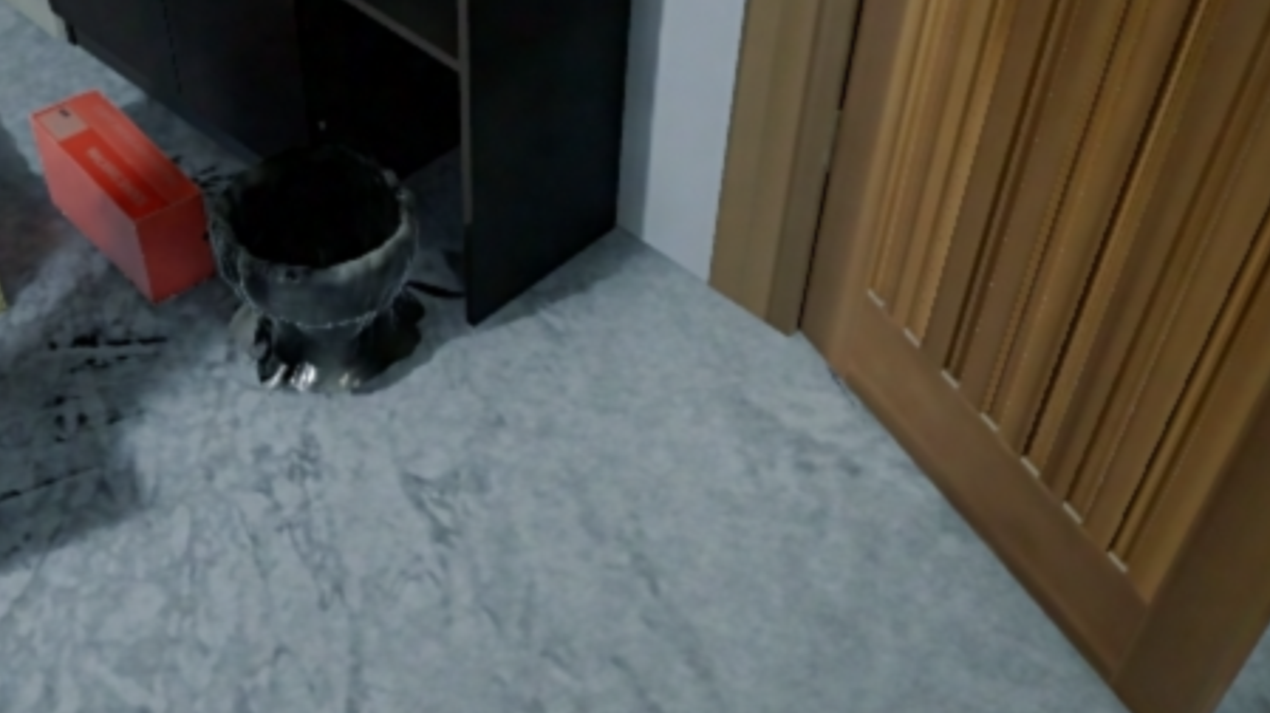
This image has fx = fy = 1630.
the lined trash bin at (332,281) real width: 25 cm
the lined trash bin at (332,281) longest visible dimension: 35 cm
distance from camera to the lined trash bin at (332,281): 217 cm
